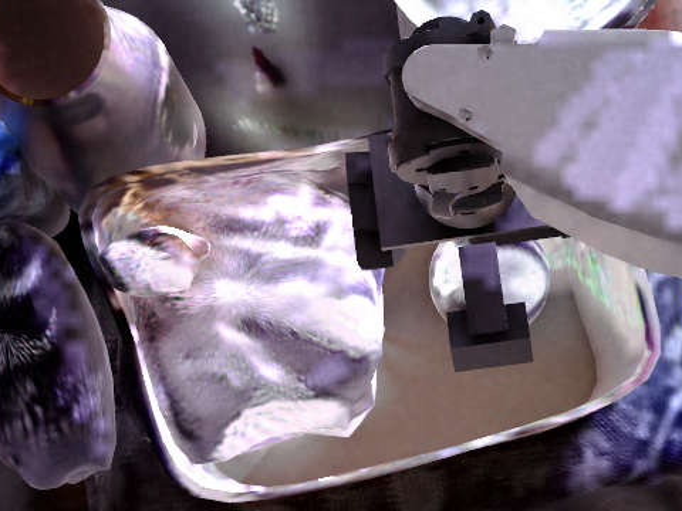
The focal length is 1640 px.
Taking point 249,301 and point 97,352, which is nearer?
point 249,301

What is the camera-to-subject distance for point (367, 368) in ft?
3.347

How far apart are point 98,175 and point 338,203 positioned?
0.153 m

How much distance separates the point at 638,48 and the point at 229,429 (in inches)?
16.27

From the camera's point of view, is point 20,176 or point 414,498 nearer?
point 20,176

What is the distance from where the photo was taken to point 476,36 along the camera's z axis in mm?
760

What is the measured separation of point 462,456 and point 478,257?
0.956 feet

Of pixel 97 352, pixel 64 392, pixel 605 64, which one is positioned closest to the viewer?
pixel 605 64

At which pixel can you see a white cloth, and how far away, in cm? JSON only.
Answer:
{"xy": [230, 361], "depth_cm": 100.3}

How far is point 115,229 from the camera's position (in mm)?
1061

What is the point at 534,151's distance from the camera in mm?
718

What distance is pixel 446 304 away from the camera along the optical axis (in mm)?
1108

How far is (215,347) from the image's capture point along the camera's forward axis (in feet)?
3.293

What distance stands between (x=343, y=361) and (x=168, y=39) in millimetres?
318

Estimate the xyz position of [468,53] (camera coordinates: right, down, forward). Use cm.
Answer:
(5.7, -9.1, 73.7)

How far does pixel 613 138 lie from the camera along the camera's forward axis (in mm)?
710

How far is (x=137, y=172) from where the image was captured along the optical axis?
39.91 inches

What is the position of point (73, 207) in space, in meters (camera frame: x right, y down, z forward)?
(-0.187, -0.033, 1.146)
